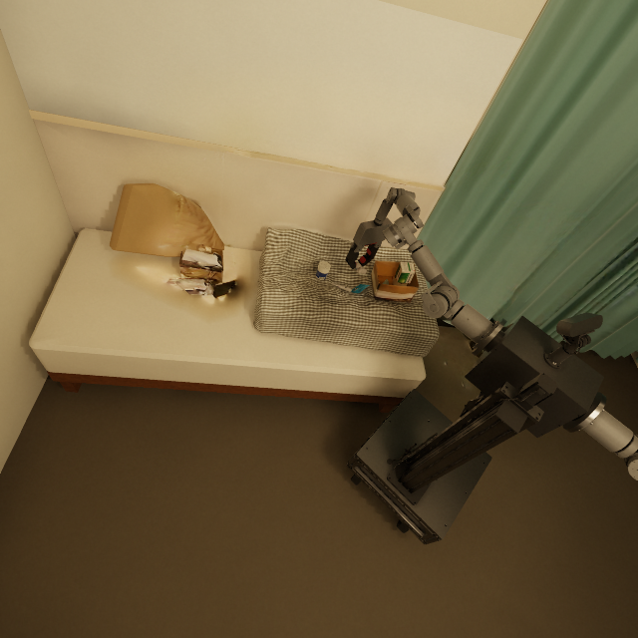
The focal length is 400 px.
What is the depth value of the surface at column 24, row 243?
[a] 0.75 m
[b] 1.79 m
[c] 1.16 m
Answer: b
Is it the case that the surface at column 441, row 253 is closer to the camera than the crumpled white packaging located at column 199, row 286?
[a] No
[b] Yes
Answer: a
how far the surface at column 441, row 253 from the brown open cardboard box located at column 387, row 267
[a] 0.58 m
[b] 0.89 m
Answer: a
